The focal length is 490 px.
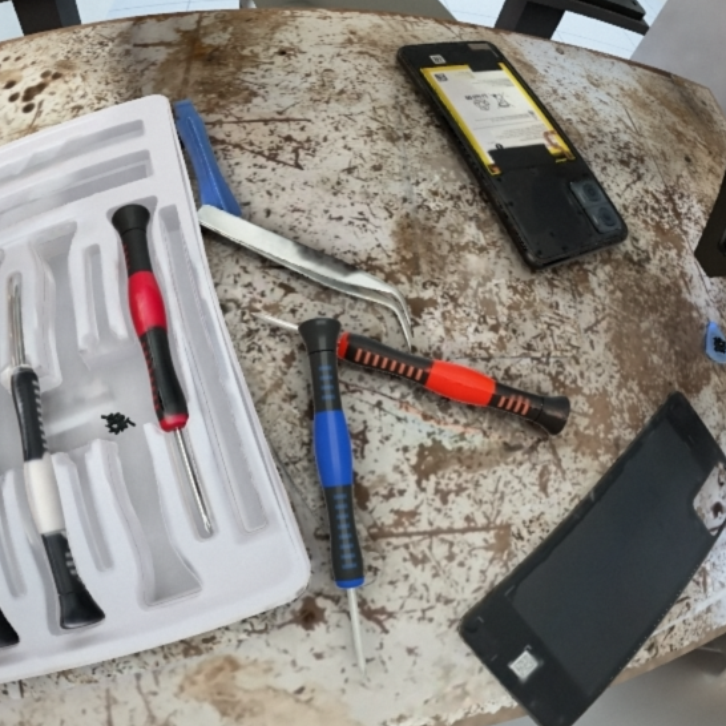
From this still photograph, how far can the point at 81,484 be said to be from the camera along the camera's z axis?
142mm

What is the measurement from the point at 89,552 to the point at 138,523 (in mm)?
22

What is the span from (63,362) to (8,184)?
0.292 feet

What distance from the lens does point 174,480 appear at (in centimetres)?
14.2

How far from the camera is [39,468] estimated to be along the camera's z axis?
0.135 m

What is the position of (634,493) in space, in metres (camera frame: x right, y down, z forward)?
(0.116, 0.058, 0.183)

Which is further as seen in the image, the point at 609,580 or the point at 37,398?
the point at 609,580

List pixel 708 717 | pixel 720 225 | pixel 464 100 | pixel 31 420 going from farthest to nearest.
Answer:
pixel 708 717 → pixel 464 100 → pixel 720 225 → pixel 31 420

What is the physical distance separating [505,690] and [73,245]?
0.233m

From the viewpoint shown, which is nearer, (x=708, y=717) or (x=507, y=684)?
(x=507, y=684)

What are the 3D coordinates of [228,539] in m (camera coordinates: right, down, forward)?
(-0.041, 0.054, 0.139)

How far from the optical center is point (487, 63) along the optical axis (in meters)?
0.247

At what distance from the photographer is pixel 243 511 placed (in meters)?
0.156

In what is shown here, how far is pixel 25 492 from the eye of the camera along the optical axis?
136 mm

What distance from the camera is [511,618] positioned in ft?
0.519

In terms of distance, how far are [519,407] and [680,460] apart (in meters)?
0.094

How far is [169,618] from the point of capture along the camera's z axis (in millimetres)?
128
